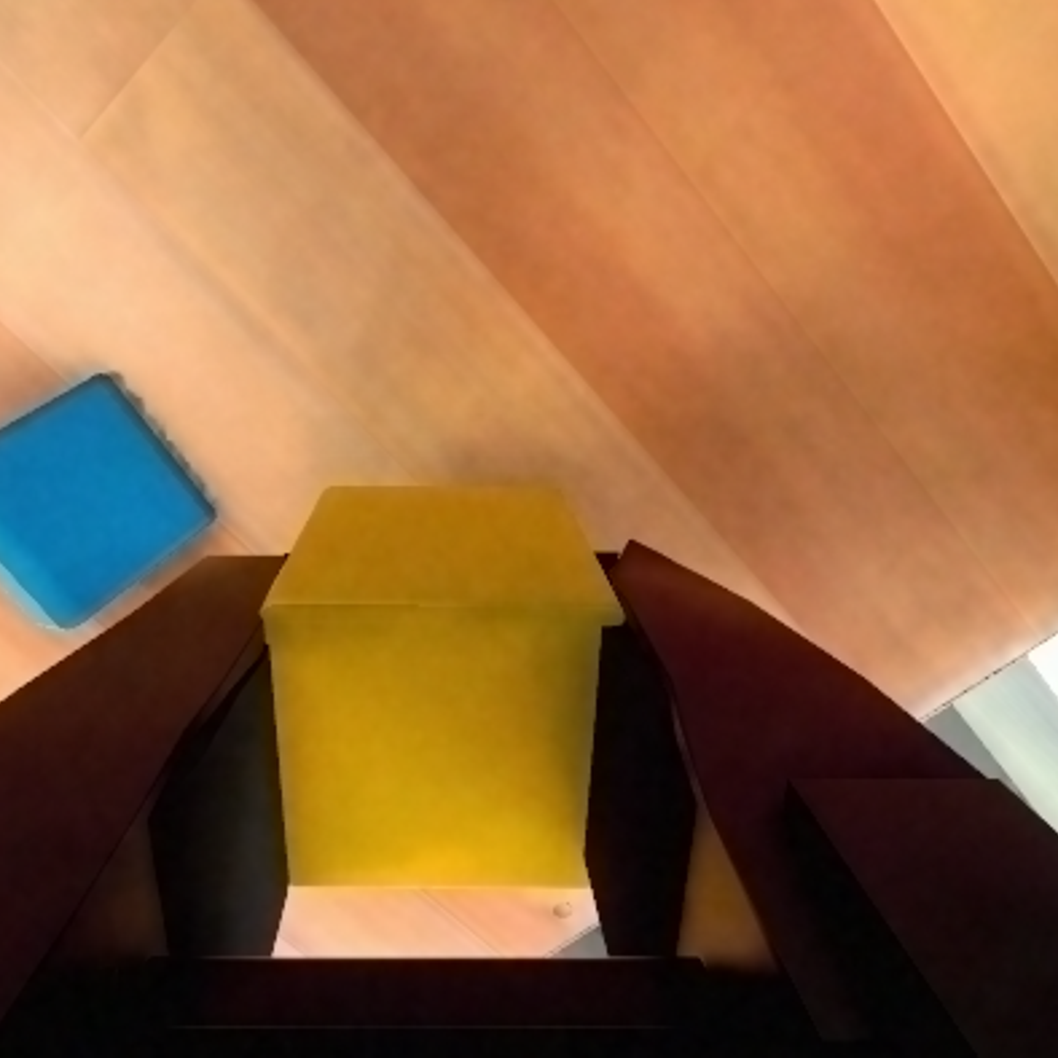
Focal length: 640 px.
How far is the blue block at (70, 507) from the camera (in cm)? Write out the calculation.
Actual size ≈ 2.9 cm
Edge pixels: (6, 424), (131, 585)
Size in the image = √((131 - 6)² + (585 - 424)²) = 204 px
Depth = focal length · actual size / size in the image = 640 · 2.9 / 204 = 9.1 cm
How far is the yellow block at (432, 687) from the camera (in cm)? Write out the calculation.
Actual size ≈ 2.6 cm
Edge pixels: (273, 687), (595, 687)
Size in the image = 595 - 273 = 322 px
Depth = focal length · actual size / size in the image = 640 · 2.6 / 322 = 5.2 cm
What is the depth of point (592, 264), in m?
0.094
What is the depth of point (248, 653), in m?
0.047
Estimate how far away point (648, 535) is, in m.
0.107
